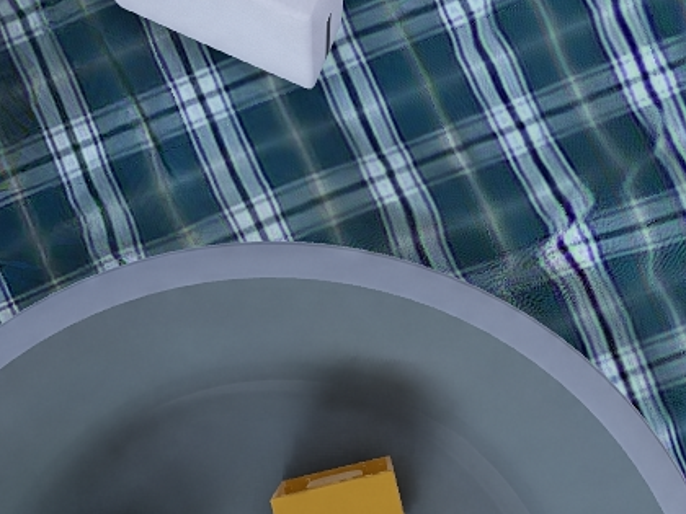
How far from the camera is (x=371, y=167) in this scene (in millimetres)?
271

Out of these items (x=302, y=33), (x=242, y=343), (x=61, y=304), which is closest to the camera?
(x=302, y=33)

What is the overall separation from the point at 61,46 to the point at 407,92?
0.317 ft

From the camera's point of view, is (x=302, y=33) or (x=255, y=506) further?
(x=255, y=506)

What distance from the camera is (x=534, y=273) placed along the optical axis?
0.273 m

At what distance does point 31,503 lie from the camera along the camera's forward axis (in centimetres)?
27.0

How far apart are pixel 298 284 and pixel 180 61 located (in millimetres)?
79

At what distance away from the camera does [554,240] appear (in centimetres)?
27.0

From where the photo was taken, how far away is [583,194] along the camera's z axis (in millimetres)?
269

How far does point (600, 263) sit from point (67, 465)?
0.158m

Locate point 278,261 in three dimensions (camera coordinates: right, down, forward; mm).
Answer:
(-16, 1, 238)

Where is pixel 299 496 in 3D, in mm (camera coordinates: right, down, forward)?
(-11, 59, 242)

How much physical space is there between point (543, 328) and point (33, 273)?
13.8 cm

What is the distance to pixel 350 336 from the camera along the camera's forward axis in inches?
10.04

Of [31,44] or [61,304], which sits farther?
[31,44]

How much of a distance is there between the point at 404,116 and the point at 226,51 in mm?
52

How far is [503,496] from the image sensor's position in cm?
27.3

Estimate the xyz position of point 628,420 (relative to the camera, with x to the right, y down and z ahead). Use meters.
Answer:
(0.070, 0.040, 0.239)

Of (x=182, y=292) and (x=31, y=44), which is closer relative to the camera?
(x=182, y=292)

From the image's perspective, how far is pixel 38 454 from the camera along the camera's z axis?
0.264 metres

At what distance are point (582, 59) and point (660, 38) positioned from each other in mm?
23

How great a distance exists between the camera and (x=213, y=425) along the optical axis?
0.273 meters

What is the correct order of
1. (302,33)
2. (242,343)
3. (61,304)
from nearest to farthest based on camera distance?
(302,33), (61,304), (242,343)
